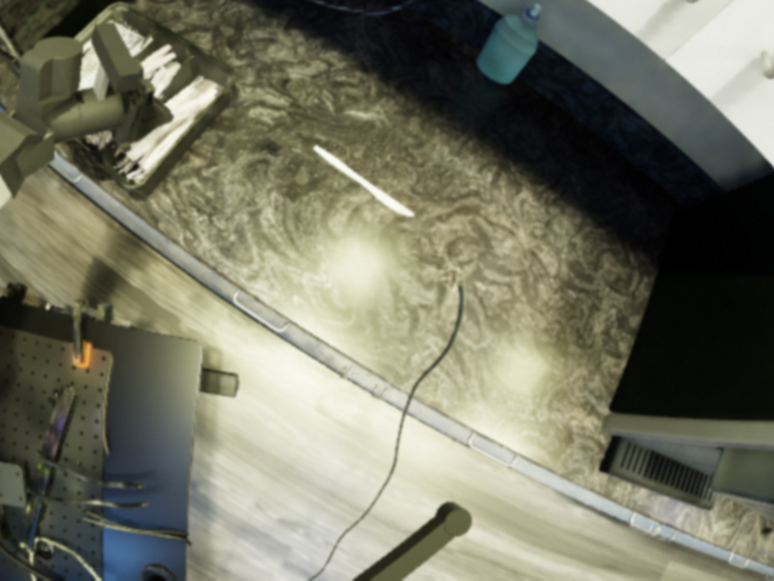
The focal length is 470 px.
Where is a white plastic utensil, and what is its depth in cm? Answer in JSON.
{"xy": [344, 168], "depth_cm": 73.2}
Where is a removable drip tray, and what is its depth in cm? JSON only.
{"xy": [664, 472], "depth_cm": 66.6}
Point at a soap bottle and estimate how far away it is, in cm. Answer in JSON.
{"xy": [522, 45], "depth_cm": 73.3}
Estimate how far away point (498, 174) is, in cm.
79.3
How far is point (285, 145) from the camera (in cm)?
72.7
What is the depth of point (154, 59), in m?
0.666
